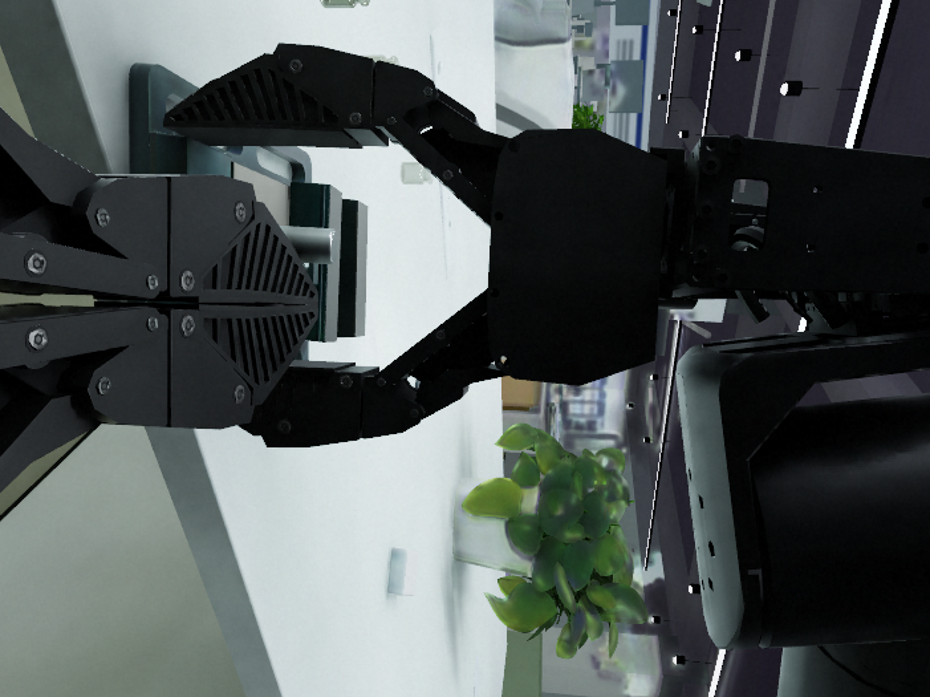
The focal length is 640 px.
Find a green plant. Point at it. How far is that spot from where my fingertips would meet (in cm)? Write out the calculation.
Where the fingertips would meet: at (275, 303), depth ≈ 20.3 cm
Green plant: at (564, 534), depth ≈ 95.9 cm
Forward = object depth − fingertip depth = 95.9 − 20.3 = 75.6 cm
Right of the fingertips ≈ 16.8 cm
Down from the fingertips ≈ 30.1 cm
Total distance = √(forward² + right² + down²) = √(75.6² + 16.8² + 30.1²) = 83.1 cm
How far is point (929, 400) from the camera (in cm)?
20.6
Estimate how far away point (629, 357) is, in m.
0.203
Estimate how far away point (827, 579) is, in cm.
18.2
